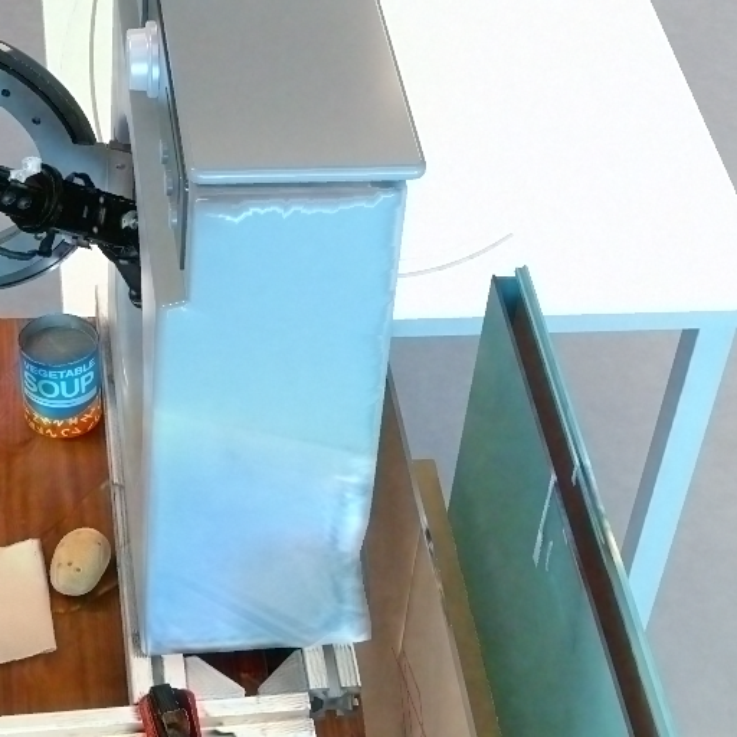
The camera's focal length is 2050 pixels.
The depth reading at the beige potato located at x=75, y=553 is 1.6 m.
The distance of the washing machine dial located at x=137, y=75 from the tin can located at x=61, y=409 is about 0.4 m.
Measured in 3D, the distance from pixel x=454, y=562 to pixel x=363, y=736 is 0.2 m.
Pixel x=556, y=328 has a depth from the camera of 2.0 m.
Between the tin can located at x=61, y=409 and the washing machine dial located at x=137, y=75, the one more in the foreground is the washing machine dial.
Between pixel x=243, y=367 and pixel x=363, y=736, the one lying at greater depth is pixel x=363, y=736.
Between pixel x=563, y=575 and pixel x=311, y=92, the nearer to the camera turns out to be pixel x=311, y=92.
